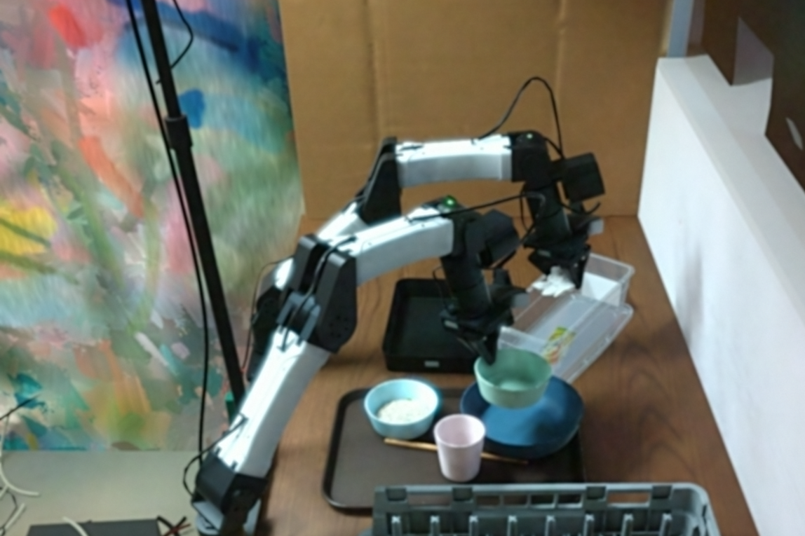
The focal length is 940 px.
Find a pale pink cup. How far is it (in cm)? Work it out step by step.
Position in the image: (453, 434)
Opposite edges: (460, 415), (460, 481)
Span in the image = 481 - 415 = 66 px
Real span: about 10.3 cm
Depth = focal length * real span / span in the image = 940 * 10.3 / 66 = 146.7 cm
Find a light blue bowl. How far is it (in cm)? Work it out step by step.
Position in the image: (418, 391)
Opposite edges: (366, 410), (434, 410)
Span in the image = 434 - 366 = 68 px
Real span: about 11.4 cm
Depth = focal length * real span / span in the image = 940 * 11.4 / 68 = 157.6 cm
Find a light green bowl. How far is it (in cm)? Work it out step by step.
Position in the image: (508, 379)
Opposite edges: (477, 378), (549, 378)
Span in the image = 549 - 477 = 72 px
Real span: about 11.7 cm
Depth = focal length * real span / span in the image = 940 * 11.7 / 72 = 152.8 cm
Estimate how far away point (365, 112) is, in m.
2.029
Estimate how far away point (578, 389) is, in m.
1.667
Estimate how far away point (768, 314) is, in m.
1.325
